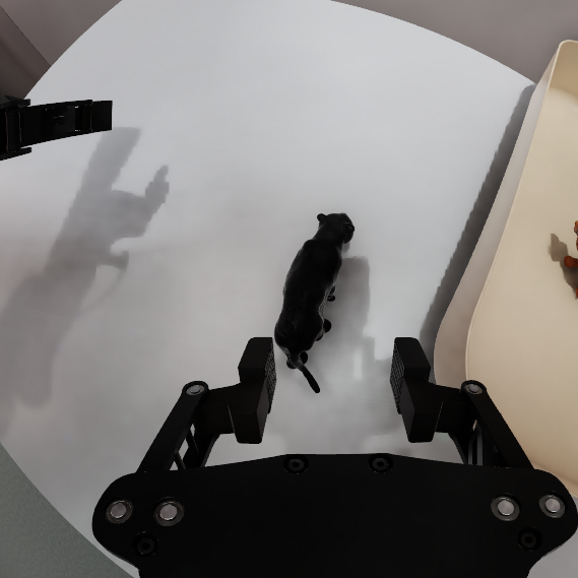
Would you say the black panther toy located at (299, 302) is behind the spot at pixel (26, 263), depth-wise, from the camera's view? no
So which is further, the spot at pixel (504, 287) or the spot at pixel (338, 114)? spot at pixel (338, 114)
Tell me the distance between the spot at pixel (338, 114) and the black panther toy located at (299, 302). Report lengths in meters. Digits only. 0.176
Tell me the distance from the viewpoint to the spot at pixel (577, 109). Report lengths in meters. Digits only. 0.216
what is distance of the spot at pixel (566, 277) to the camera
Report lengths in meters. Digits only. 0.192
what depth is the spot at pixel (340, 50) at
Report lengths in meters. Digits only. 0.268
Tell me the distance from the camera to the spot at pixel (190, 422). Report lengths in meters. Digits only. 0.076
